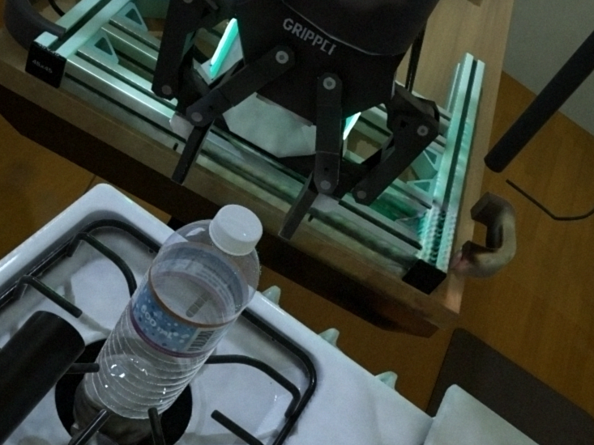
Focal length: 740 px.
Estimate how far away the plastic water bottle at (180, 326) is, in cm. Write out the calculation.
Physical size: about 6.1 cm
Opposite edges: (132, 296), (213, 348)
Apparent size = sqrt((213 - 132)^2 + (348 - 296)^2) = 96 px
Depth = focal length * physical size / apparent size = 740 * 6.1 / 96 = 47.0 cm
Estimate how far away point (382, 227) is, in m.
0.834
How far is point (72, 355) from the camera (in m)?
0.471
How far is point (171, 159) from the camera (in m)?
0.804
